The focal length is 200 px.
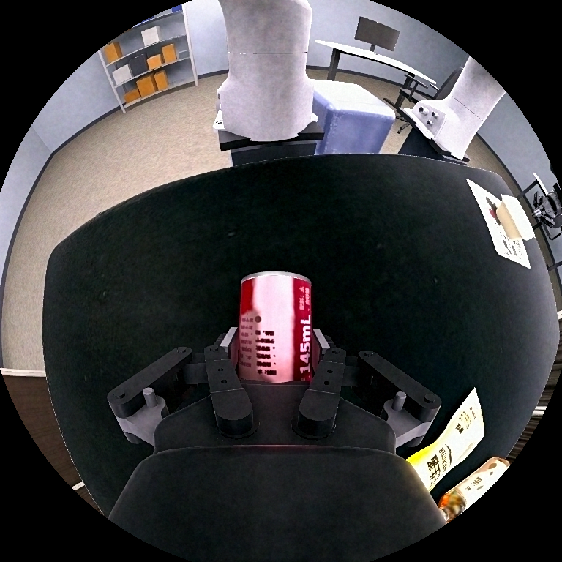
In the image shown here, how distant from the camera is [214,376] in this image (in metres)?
0.07

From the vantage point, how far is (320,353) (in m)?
0.12

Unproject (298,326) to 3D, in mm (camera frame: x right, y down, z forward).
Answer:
(11, 28, 125)

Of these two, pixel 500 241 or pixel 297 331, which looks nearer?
pixel 297 331

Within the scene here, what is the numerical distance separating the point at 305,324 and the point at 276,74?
11.47 inches

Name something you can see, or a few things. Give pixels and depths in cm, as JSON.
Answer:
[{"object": "white yellow spouted pouch", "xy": [425, 455], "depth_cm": 12.9}]

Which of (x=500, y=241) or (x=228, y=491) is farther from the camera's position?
(x=500, y=241)

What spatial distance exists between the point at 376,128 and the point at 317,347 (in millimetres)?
528

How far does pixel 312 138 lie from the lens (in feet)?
0.91

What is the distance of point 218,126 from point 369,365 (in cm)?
37.6

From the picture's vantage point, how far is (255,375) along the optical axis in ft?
0.37

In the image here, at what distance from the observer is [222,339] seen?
0.436ft

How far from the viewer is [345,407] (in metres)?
0.06

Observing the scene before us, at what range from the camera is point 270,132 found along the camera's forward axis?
0.800 feet

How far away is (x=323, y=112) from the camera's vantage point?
33.2cm

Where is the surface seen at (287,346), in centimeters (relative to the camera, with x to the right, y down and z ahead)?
(0.4, 3.9, 11.8)

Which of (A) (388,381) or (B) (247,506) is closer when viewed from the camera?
(B) (247,506)

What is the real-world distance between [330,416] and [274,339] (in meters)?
0.07
